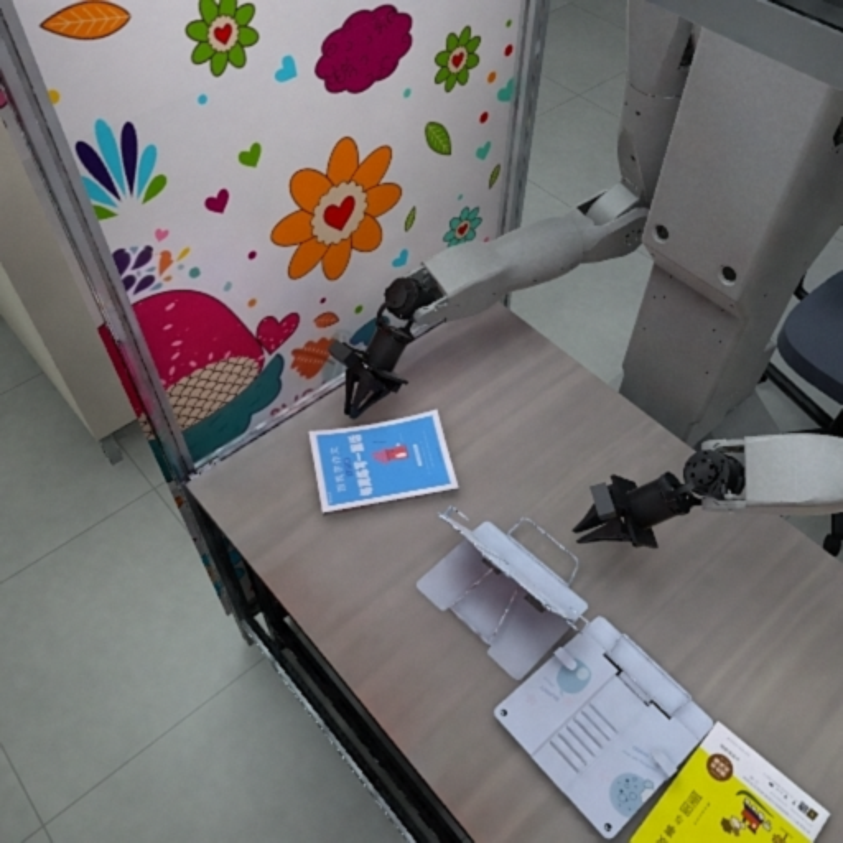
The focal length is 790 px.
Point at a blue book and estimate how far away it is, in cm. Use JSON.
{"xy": [346, 476], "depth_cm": 130.3}
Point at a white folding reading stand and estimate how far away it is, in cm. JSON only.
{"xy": [573, 675], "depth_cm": 110.7}
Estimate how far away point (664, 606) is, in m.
1.19
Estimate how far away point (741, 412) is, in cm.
176.7
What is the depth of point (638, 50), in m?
1.15
